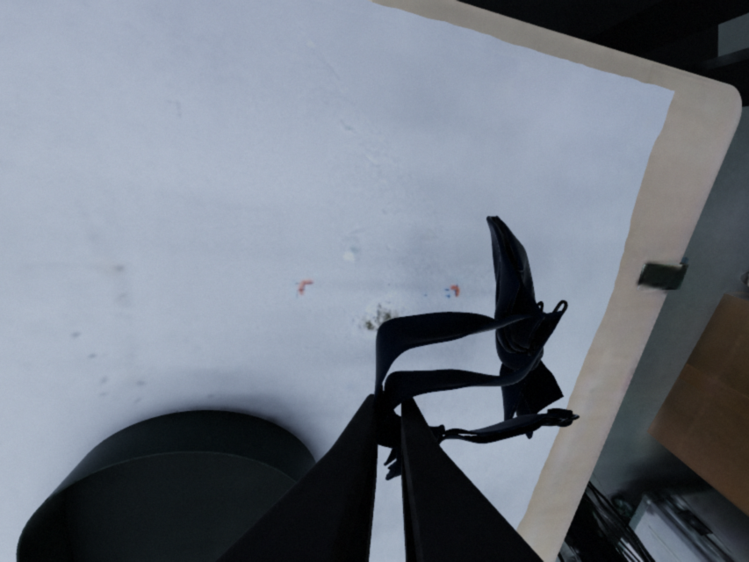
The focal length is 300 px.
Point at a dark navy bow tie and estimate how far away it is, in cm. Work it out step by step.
Position in the image: (522, 371)
Opposite edges: (375, 366), (566, 310)
Span in the image = sqrt((566 - 375)**2 + (366 - 310)**2) = 199 px
True span ~ 6.0 cm
Depth = focal length * true span / span in the image = 300 * 6.0 / 199 = 9.0 cm
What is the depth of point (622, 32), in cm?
44.0
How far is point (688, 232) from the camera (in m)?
0.262
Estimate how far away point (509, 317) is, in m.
0.090
